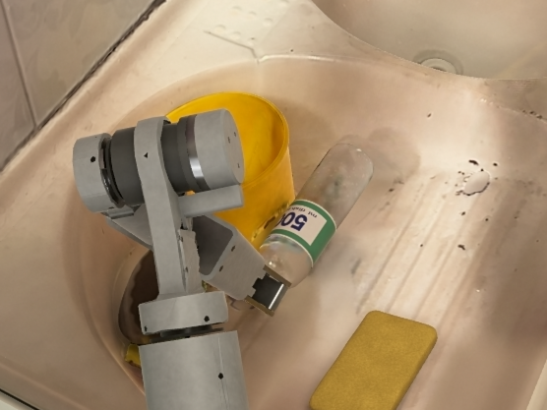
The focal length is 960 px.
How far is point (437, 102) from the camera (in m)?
1.004
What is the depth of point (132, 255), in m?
1.020
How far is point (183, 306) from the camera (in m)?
0.529
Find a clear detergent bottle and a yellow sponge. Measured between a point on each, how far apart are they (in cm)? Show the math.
Clear detergent bottle: at (290, 262), depth ~ 90.8 cm
Yellow sponge: at (388, 372), depth ~ 82.8 cm
Offset across the image ~ 12.2 cm
Depth offset = 90.8 - 82.8 = 8.0 cm
Straight-line distance = sqrt(offset across the image**2 + depth offset**2) = sqrt(12.2**2 + 8.0**2) = 14.6 cm
